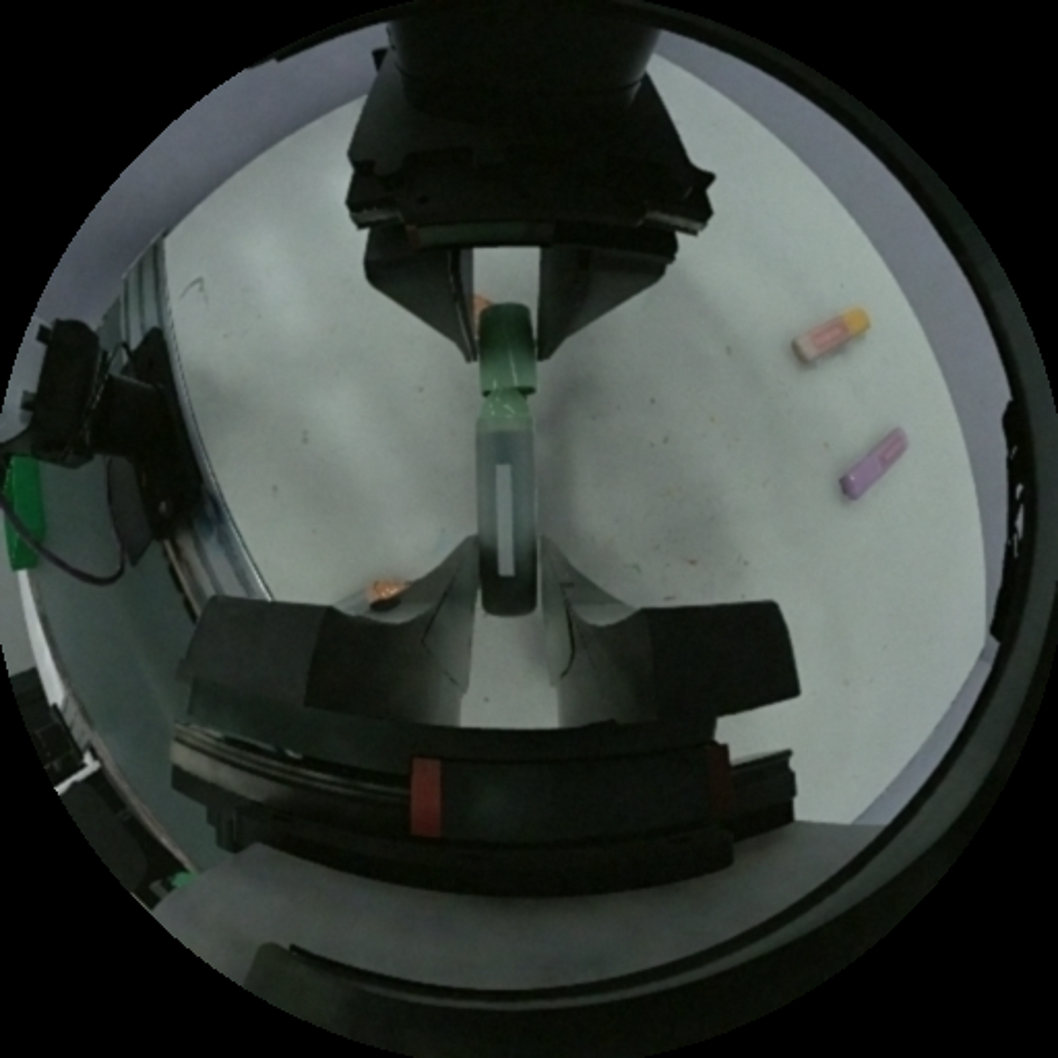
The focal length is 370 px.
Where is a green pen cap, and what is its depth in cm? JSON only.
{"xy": [496, 348], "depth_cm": 13.6}
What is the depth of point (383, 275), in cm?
7.0
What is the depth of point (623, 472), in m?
0.216
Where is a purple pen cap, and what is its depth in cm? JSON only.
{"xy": [852, 486], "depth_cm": 20.5}
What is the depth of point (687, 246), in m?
0.208
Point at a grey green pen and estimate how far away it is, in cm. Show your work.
Location: (501, 441)
Edges: (506, 388), (506, 617)
Span in pixels = 617 - 388 = 229 px
Actual span ≈ 9.0 cm
Depth = focal length · actual span / span in pixels = 370 · 9.0 / 229 = 14.5 cm
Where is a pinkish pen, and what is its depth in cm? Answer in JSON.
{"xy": [839, 333], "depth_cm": 19.9}
